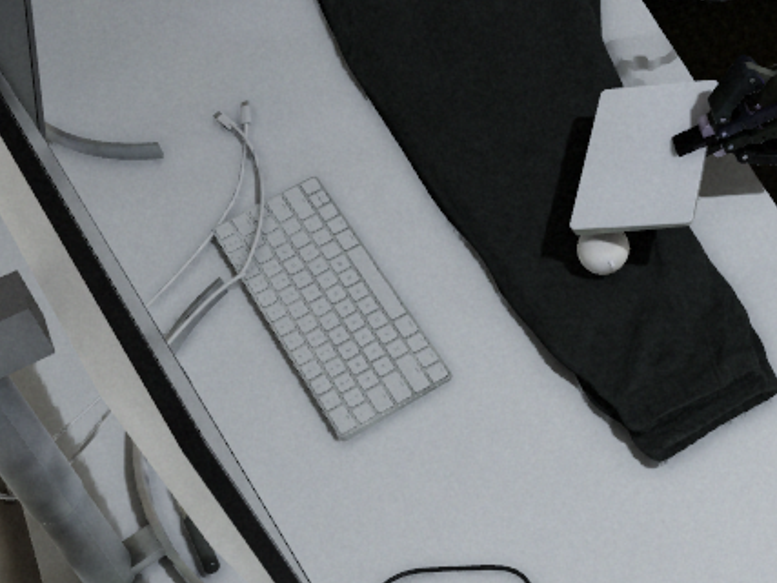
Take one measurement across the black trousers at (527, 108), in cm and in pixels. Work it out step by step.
True span ≈ 22.1 cm
Opposite edges: (411, 164), (614, 67)
Span in pixels = √((614 - 411)² + (164 - 67)²) = 225 px
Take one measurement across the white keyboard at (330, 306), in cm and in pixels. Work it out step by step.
True span ≈ 11.5 cm
Opposite edges: (278, 339), (383, 273)
Span in pixels = √((383 - 278)² + (339 - 273)²) = 124 px
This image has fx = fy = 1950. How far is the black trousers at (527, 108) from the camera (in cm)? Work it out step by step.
Distance = focal length × true span / span in pixels = 1950 × 22.1 / 225 = 191.5 cm
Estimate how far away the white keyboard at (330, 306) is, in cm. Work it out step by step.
Distance = focal length × true span / span in pixels = 1950 × 11.5 / 124 = 180.8 cm
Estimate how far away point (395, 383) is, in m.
1.743
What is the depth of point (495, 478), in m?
1.674
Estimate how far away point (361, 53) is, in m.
1.990
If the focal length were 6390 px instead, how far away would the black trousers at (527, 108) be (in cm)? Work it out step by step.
Distance = focal length × true span / span in pixels = 6390 × 22.1 / 225 = 627.6 cm
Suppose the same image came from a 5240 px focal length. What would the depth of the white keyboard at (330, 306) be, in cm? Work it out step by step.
Distance = focal length × true span / span in pixels = 5240 × 11.5 / 124 = 486.0 cm
